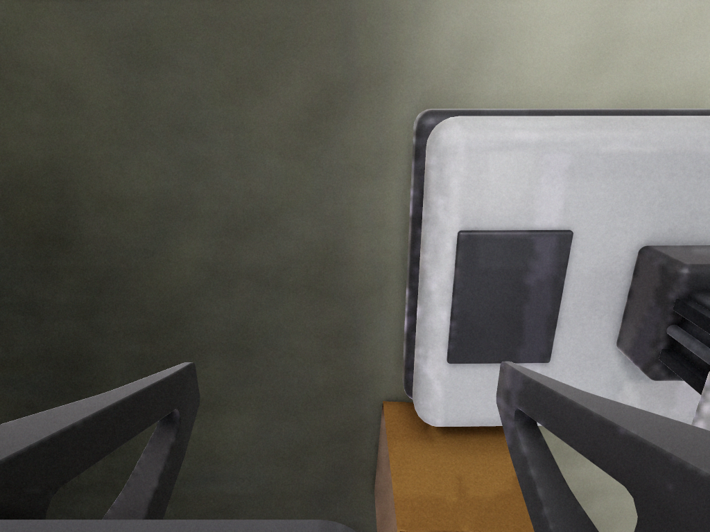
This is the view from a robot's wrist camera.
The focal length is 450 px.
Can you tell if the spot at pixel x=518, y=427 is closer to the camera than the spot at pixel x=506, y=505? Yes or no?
yes
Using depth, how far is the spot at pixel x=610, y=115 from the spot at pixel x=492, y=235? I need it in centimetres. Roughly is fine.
25
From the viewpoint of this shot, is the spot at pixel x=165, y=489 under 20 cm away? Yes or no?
yes
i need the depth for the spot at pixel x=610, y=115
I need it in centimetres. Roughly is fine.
62
